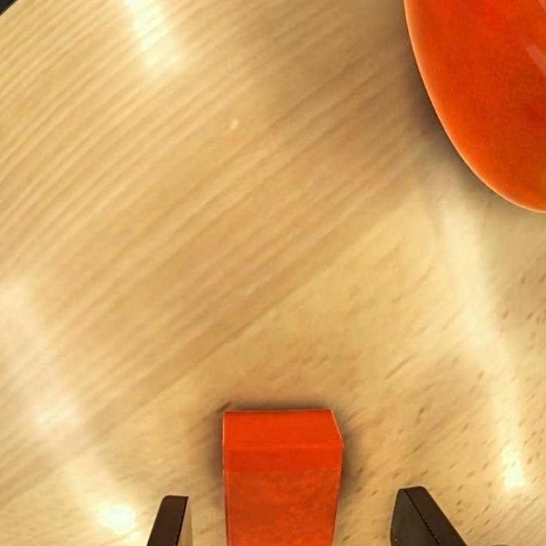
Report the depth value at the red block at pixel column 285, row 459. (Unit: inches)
3.3 in
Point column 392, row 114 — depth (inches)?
3.8 in
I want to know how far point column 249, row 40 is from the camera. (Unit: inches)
3.6 in
